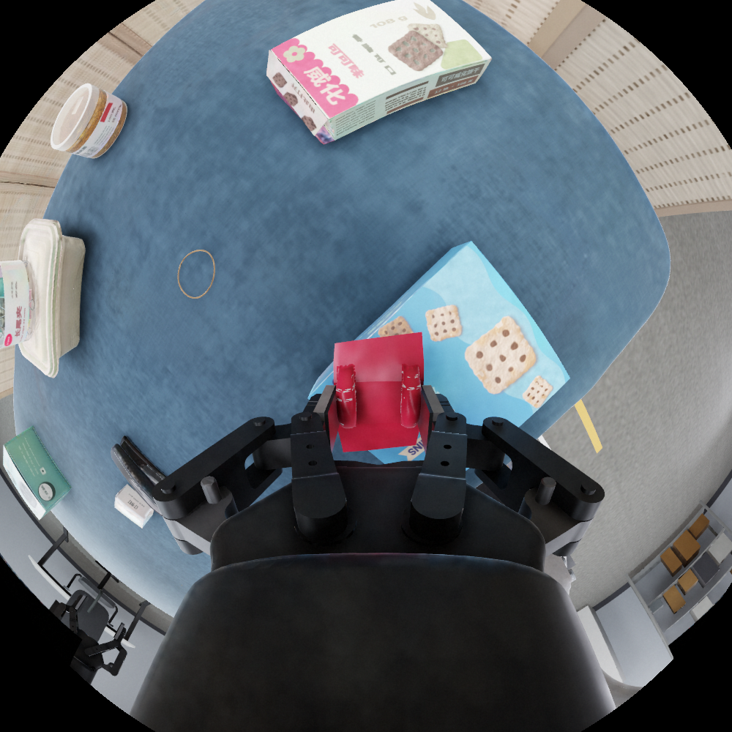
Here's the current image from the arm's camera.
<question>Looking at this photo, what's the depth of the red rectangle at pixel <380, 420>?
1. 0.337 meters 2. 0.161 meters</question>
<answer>2. 0.161 meters</answer>
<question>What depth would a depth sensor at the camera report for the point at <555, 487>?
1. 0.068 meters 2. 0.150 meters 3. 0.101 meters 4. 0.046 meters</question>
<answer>1. 0.068 meters</answer>
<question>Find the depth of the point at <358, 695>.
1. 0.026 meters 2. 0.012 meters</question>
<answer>2. 0.012 meters</answer>
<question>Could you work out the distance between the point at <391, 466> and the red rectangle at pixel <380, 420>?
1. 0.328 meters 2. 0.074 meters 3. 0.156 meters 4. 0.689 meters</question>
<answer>2. 0.074 meters</answer>
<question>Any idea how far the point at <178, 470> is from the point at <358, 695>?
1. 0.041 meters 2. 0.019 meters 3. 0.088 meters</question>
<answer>3. 0.088 meters</answer>
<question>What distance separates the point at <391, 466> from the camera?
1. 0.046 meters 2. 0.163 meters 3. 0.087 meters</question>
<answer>3. 0.087 meters</answer>
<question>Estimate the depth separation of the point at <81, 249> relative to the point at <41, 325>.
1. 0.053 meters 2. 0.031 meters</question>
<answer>2. 0.031 meters</answer>
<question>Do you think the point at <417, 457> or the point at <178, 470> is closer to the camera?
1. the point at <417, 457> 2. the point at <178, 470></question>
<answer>2. the point at <178, 470></answer>
